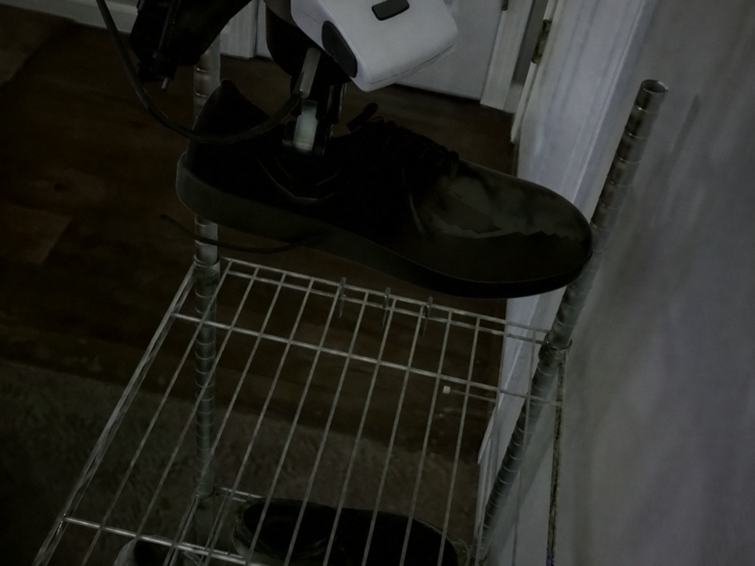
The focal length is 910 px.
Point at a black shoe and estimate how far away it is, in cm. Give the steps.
Pixel: (257, 190)
Edge pixels: (186, 151), (593, 237)
Size in pixels = √((593 − 186)² + (237 − 151)²) = 416 px
Physical size ≈ 30.7 cm
Distance = focal length × physical size ÷ size in pixels = 910 × 30.7 ÷ 416 = 67.2 cm
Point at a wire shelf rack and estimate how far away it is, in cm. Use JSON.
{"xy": [609, 211], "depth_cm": 81.0}
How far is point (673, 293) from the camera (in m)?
0.70
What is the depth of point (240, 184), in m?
0.66
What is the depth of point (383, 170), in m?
0.64
